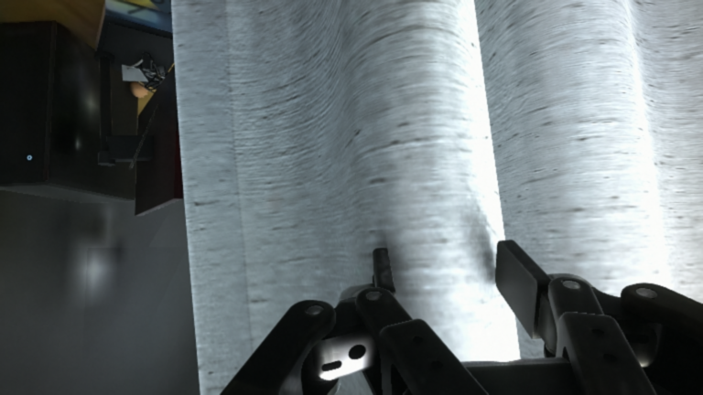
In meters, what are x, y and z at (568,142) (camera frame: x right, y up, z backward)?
(0.135, 0.034, -0.244)

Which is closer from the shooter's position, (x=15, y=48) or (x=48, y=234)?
(x=15, y=48)

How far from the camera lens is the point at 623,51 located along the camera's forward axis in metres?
0.250

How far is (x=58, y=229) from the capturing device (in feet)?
5.330

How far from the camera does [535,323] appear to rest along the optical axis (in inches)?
5.10

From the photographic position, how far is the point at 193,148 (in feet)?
0.899

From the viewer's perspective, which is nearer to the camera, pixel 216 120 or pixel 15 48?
pixel 216 120

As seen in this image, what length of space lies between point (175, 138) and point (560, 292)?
102.1 centimetres

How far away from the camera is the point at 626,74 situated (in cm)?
24.7

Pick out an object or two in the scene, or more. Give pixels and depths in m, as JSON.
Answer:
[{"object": "flat rectangular box", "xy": [160, 19], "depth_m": 1.152}]

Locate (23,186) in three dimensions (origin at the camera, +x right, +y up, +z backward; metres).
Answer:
(-0.965, 0.034, -1.155)

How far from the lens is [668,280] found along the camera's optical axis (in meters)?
0.263

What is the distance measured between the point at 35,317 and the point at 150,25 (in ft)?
3.936

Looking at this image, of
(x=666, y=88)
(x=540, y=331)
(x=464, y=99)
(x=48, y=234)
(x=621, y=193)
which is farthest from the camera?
(x=48, y=234)

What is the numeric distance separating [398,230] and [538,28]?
7.61 inches

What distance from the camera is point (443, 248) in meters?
0.153

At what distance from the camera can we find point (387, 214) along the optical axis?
0.161 m

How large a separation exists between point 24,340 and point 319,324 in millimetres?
1860
